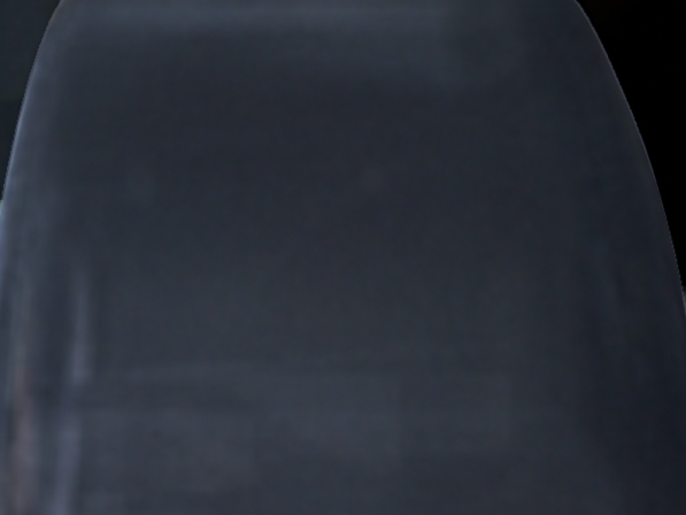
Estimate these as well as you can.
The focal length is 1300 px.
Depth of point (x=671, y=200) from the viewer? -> 79.2 centimeters.
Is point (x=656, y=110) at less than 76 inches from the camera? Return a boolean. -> True
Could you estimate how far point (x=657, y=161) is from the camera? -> 78.2 centimeters.
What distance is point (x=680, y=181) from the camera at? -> 79.3 centimeters.
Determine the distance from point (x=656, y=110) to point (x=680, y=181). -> 6.9 centimeters.
